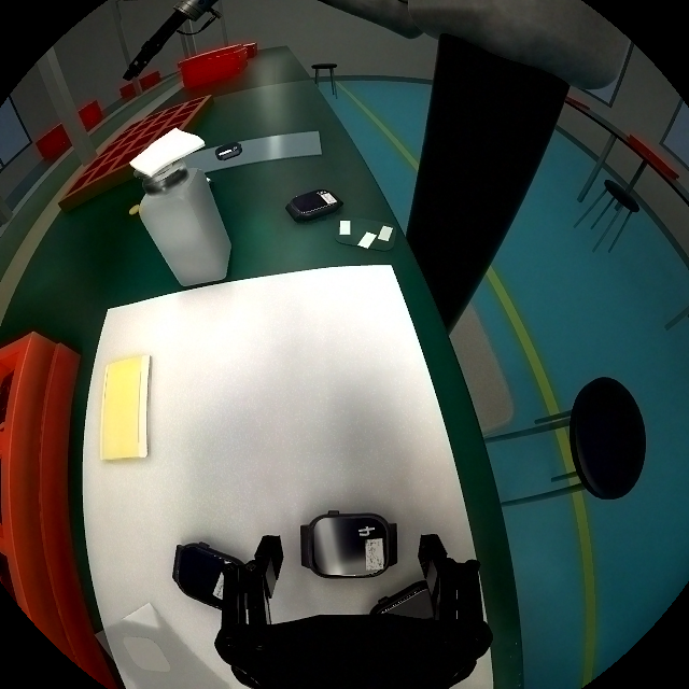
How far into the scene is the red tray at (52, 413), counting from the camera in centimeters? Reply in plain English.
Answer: 15.2 cm from the camera.
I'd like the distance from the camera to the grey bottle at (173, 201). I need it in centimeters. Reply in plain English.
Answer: The depth is 15.8 cm.
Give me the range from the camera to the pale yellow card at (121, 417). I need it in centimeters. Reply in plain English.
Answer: That's 17.3 cm.
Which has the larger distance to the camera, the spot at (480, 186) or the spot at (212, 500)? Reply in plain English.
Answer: The spot at (480, 186), it's more distant.
